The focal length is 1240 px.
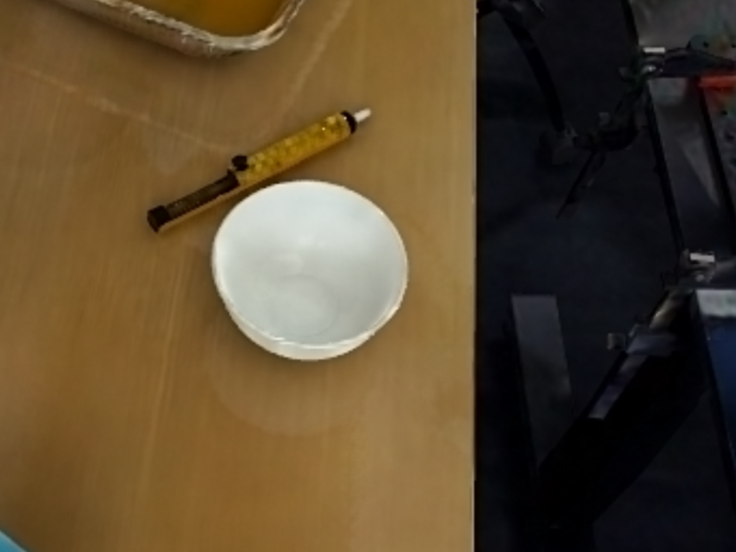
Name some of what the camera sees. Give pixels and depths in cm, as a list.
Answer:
- white bowl (319, 286): 85.3 cm
- yellow cylinder (237, 176): 88.2 cm

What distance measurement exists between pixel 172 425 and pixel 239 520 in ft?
0.25

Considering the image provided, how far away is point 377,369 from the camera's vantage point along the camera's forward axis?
0.84 m

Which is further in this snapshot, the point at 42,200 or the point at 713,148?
the point at 713,148

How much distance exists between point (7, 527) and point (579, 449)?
0.88 meters

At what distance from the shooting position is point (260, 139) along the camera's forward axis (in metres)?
0.93

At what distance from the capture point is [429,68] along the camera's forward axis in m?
0.98

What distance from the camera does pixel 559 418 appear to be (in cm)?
166.5

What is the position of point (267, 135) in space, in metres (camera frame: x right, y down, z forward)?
(-0.075, -0.105, 0.928)

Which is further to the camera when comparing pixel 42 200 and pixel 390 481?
pixel 42 200

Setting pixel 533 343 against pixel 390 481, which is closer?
pixel 390 481

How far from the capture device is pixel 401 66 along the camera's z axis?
982 millimetres

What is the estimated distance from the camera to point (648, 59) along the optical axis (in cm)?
105.9

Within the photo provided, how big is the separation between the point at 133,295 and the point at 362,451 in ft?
0.62

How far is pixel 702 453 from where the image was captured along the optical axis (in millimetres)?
1756

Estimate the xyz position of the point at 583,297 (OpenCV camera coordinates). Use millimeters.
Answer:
(313, 32, 1863)

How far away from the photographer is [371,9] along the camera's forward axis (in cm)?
100.9

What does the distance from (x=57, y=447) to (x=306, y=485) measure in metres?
0.16
